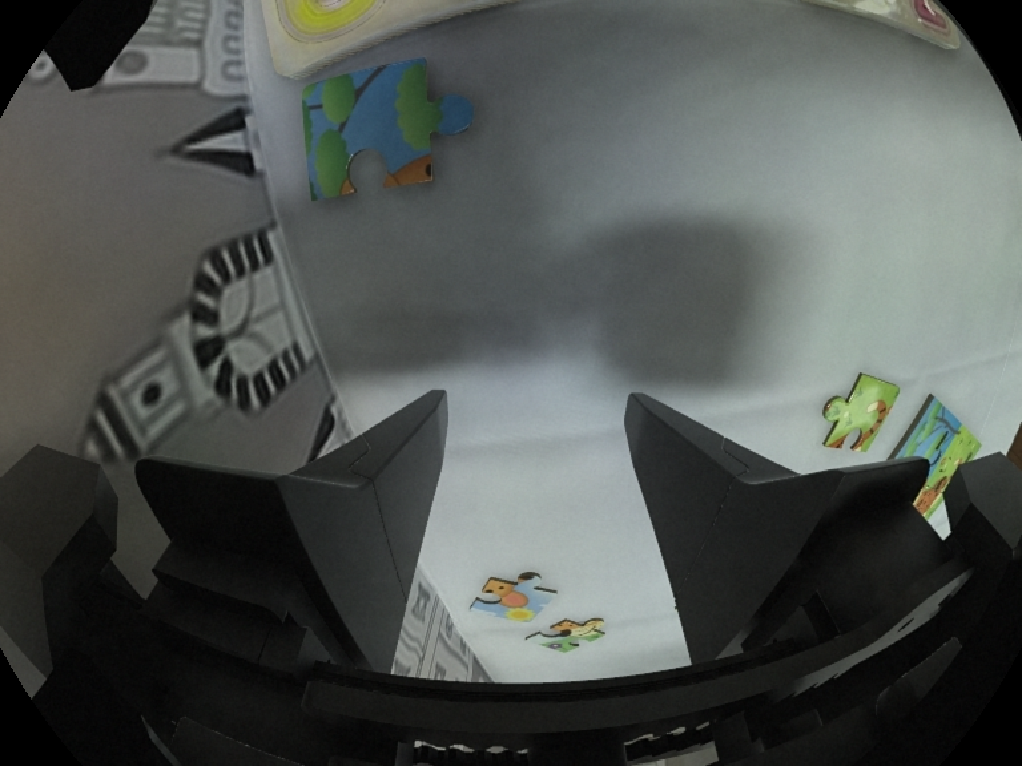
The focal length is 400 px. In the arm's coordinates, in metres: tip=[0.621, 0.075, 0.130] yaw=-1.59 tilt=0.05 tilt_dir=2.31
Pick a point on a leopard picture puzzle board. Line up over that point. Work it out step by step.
Leopard picture puzzle board: at (930, 428)
Going straight down, the gripper lands at: (536, 362)
Gap right in the image ≈ 0.251 m
Gap up in the image ≈ -0.028 m
Image right, in the arm's axes = (cos(yaw), sin(yaw)) = (cos(-1.59), sin(-1.59)) = (-0.019, -1.000)
Image up, in the arm's axes = (-sin(yaw), cos(yaw)) = (1.000, -0.019)
Move = gap right * image right + gap up * image up = 0.251 * (-0.019, -1.000) + (-0.028) * (1.000, -0.019) = (-0.033, -0.250) m
Target = tip + move = (0.621, 0.075) + (-0.033, -0.250) = (0.588, -0.175) m
Distance to move = sqrt((-0.033)^2 + (-0.250)^2) = 0.252 m
Lined up to begin with (within 0.02 m)? 0.252 >= 0.02, so no
